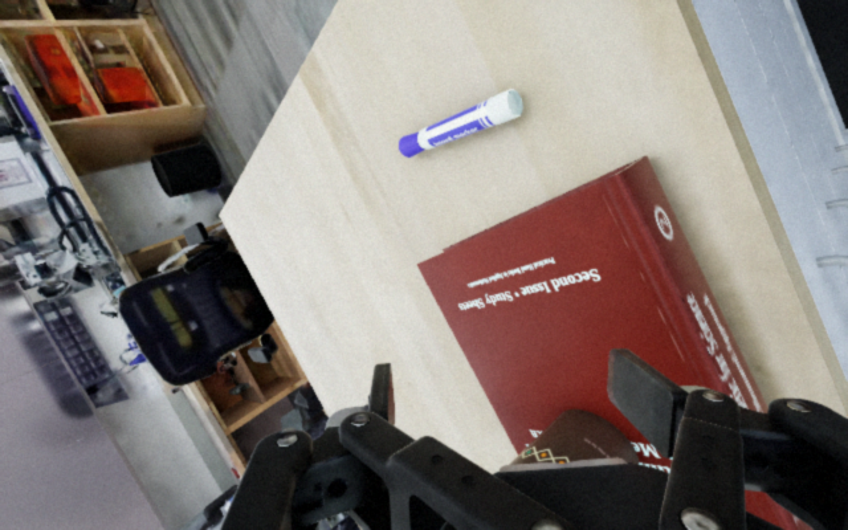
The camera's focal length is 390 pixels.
Operator: Does the surface at (396, 200) lie left or right of the jaws?
Robot: left
Operator: Please say if the surface at (746, 56) is on the left or right of the tool.
Robot: right
Operator: The marker located at (467, 126) or the surface at (453, 418) — which is the hand nearer to?
Robot: the marker located at (467, 126)
Operator: How much up-down offset separates the surface at (396, 200) from the TCP's approach line in the tool frame? Use centimeters. No need to be exact. Don't use digits.
Robot: six centimetres up
